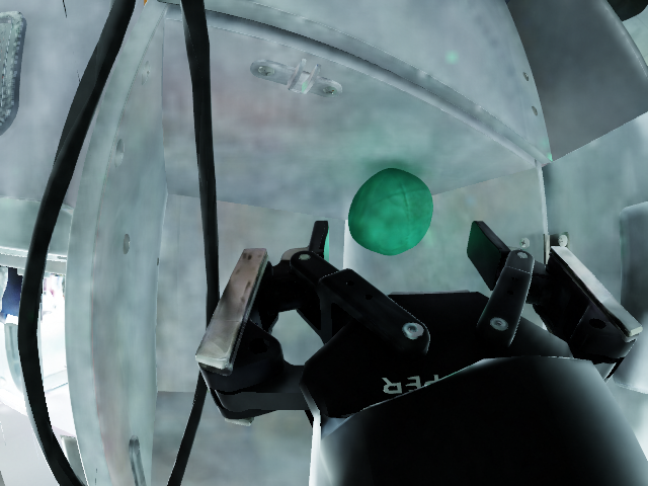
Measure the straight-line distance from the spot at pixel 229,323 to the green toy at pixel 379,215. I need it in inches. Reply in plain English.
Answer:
Best guess: 5.5 inches.
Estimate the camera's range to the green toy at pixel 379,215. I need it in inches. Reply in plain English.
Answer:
7.9 inches or so.
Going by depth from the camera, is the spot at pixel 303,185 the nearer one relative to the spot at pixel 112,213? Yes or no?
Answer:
no
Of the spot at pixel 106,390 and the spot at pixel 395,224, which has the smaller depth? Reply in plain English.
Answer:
I'd say the spot at pixel 106,390.
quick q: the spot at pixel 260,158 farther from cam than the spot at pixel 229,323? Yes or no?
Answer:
yes
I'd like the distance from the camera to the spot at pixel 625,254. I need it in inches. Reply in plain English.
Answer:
Its depth is about 3.6 inches.
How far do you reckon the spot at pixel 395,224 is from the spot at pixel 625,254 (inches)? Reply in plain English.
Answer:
Approximately 5.6 inches.
